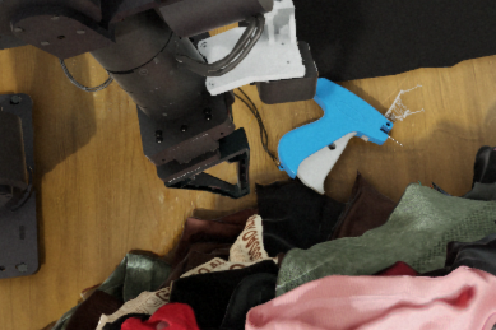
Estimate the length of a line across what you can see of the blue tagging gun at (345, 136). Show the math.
Physical size ≈ 12.1 cm
Endpoints: (312, 189), (367, 102)
Apparent size = √((367 − 312)² + (189 − 102)²) = 103 px
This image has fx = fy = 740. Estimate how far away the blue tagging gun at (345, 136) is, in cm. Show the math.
Distance from the camera = focal length × physical size / apparent size = 740 × 12.1 / 103 = 86.9 cm
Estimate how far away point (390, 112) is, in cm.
88.0
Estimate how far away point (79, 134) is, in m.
0.82
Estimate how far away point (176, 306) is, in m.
0.60
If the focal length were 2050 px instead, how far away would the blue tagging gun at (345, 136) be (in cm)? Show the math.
Distance from the camera = focal length × physical size / apparent size = 2050 × 12.1 / 103 = 240.8 cm
